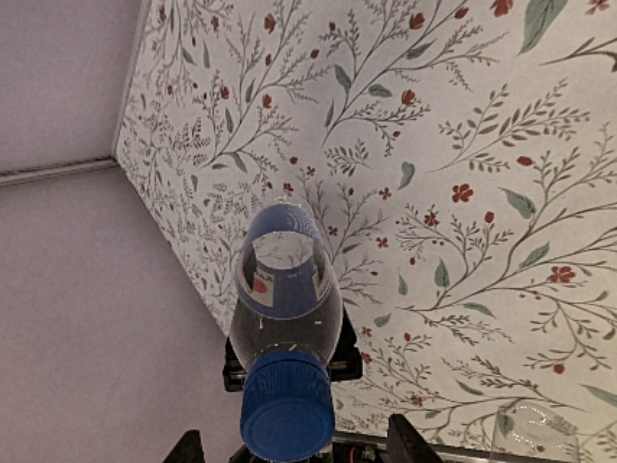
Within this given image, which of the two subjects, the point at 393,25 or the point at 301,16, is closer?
the point at 393,25

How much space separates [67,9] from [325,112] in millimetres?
377

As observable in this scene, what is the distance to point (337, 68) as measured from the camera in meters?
0.27

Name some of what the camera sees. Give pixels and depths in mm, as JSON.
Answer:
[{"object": "clear bottle", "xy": [275, 298], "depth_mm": 116}, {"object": "blue bottle cap", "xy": [304, 424], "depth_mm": 86}]

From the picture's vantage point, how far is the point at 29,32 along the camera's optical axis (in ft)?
1.20

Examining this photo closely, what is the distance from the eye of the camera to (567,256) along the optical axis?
0.726 ft

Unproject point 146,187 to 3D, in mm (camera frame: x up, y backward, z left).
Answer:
(93, -602, 344)

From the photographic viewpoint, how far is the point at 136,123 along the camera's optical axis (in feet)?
1.75

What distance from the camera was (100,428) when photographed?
0.49m

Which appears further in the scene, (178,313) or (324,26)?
(178,313)

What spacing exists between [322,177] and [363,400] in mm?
335

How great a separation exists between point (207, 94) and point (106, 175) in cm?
43.0

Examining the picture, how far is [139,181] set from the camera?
0.61 m

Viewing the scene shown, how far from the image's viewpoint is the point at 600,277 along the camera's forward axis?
0.702ft

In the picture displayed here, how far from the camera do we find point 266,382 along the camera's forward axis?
0.287 feet

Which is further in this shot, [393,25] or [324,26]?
[324,26]

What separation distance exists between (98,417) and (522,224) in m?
0.68

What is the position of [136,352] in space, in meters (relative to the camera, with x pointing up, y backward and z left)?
(-0.239, -0.561, 0.341)
